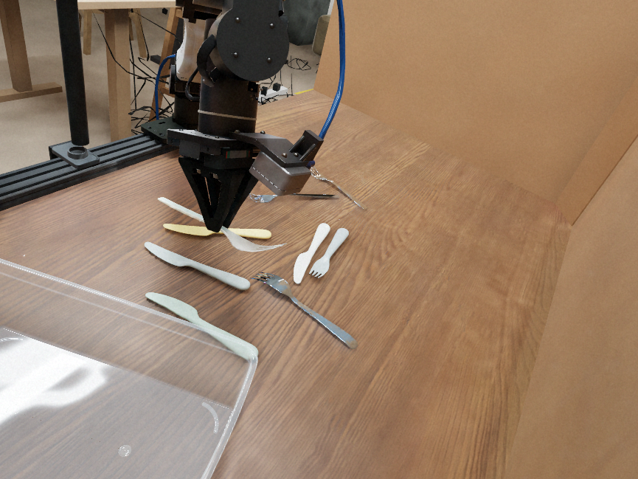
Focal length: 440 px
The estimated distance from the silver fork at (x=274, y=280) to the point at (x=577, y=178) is 84.1 cm.
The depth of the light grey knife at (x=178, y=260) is 64.5 cm.
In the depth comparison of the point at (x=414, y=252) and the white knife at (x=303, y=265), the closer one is the white knife at (x=303, y=265).
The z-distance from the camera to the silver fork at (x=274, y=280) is 64.4 cm.
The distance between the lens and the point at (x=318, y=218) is 82.5 cm.
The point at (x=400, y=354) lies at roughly 61.2 cm from the camera.
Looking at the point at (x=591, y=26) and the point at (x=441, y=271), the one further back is the point at (x=591, y=26).
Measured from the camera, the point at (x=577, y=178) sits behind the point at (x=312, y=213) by 22.4 cm.
